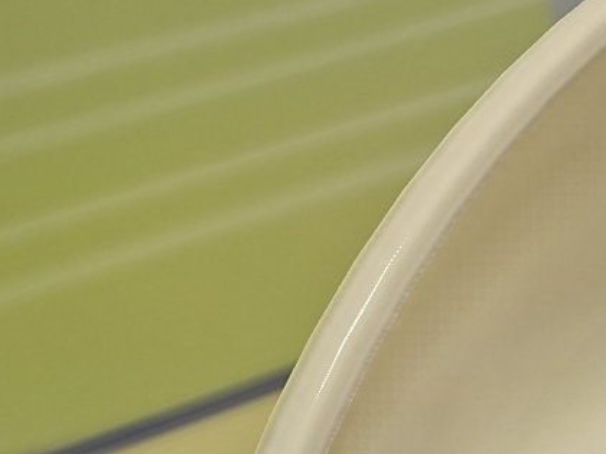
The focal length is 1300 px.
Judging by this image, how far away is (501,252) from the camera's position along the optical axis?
0.08 m

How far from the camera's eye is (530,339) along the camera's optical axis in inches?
3.83

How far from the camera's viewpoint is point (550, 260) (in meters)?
0.09

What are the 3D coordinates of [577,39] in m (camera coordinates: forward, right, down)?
(0.061, 0.013, -0.009)

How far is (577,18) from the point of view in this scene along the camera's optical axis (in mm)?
62

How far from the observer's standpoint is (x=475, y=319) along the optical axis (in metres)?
0.09

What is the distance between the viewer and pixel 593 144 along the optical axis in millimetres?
81

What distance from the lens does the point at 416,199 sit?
58mm

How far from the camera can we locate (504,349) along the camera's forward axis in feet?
0.31

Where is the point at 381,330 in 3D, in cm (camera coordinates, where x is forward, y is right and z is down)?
(5.6, 0.3, 0.5)

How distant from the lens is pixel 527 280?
9.2 cm

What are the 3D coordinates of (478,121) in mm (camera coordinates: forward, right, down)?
(59, 8, -5)
